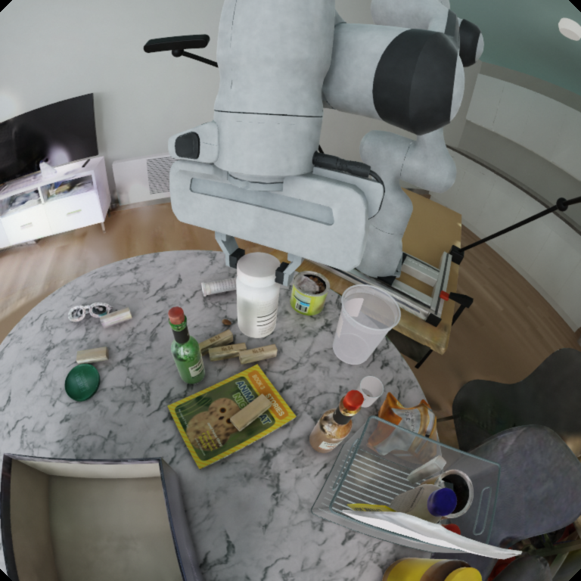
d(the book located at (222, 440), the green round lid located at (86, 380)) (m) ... 0.300
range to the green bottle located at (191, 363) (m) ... 0.427
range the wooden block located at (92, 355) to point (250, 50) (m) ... 0.576
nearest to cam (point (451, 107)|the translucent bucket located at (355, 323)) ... point (451, 107)
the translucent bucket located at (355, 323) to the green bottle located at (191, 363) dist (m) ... 0.287
